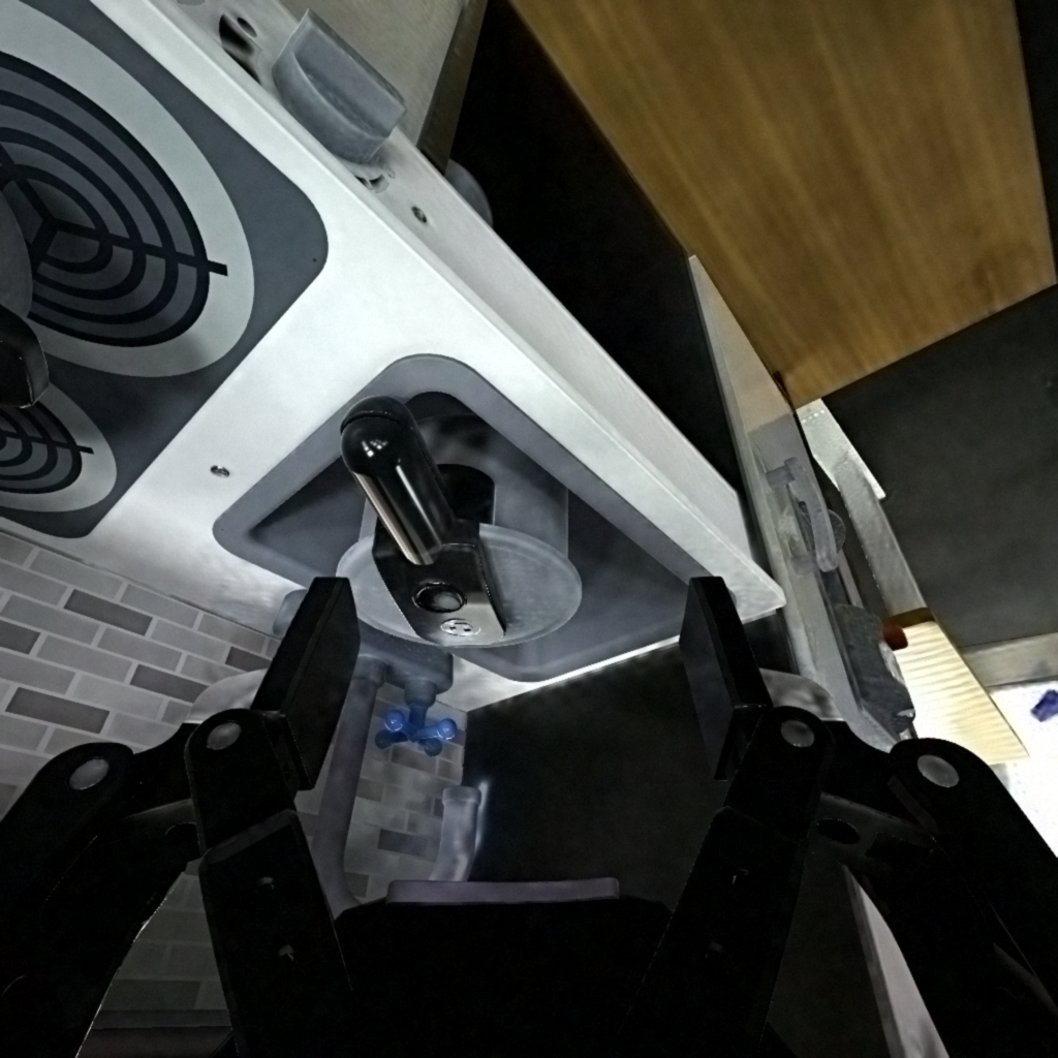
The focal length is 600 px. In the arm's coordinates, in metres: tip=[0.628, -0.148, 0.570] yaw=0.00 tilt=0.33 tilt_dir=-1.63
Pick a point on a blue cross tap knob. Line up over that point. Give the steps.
Blue cross tap knob: pixel (397, 721)
Where the gripper would land: above the image
Error right in the image ≈ -0.079 m
Error up in the image ≈ -0.240 m
Image right, in the arm's axes = (cos(yaw), sin(yaw)) = (cos(0.00), sin(0.00)) = (1.000, 0.000)
Image up, in the arm's axes = (-sin(yaw), cos(yaw)) = (0.000, 1.000)
Move = error right * image right + error up * image up = -0.079 * (1.000, 0.000) + (-0.240) * (0.000, 1.000) = (-0.079, -0.240) m
Goal = tip + move = (0.628, -0.148) + (-0.079, -0.240) = (0.549, -0.388) m
Distance to move = sqrt((-0.079)^2 + (-0.240)^2) = 0.253 m
Lined up before the move (within 0.02 m)? 0.253 >= 0.02, so no
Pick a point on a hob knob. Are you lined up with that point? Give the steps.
Hob knob: pixel (320, 100)
Where the gripper would land: above the image
Error right in the image ≈ -0.067 m
Error up in the image ≈ 0.054 m, after correcting for the viewing angle (in raw pixels, the point is below the landing spot)
Image right, in the arm's axes = (cos(yaw), sin(yaw)) = (cos(0.00), sin(0.00)) = (1.000, 0.000)
Image up, in the arm's axes = (-sin(yaw), cos(yaw)) = (0.000, 1.000)
Move = error right * image right + error up * image up = -0.067 * (1.000, 0.000) + 0.054 * (0.000, 1.000) = (-0.067, 0.054) m
Goal = tip + move = (0.628, -0.148) + (-0.067, 0.054) = (0.561, -0.094) m
Distance to move = sqrt((-0.067)^2 + 0.054^2) = 0.086 m
Lined up (within 0.02 m)? 0.086 >= 0.02, so no
